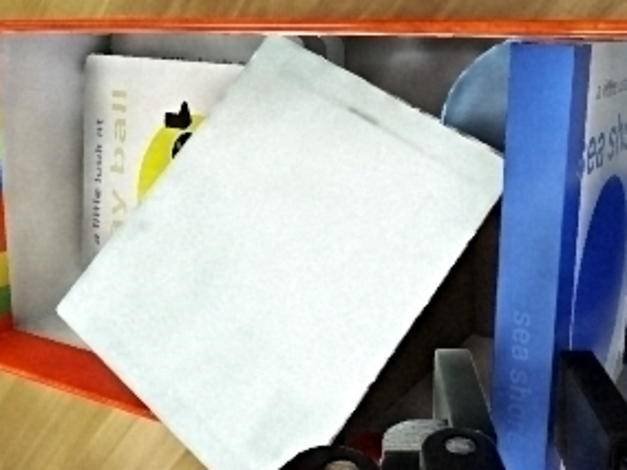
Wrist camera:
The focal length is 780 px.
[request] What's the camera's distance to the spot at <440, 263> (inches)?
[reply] 7.2 inches
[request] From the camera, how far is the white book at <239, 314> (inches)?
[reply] 7.9 inches
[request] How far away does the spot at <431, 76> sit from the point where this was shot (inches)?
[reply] 10.0 inches
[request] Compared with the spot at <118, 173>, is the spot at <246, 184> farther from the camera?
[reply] No
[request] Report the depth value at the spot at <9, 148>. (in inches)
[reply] 10.7 inches
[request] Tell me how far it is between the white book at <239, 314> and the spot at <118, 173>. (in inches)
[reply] 4.1 inches
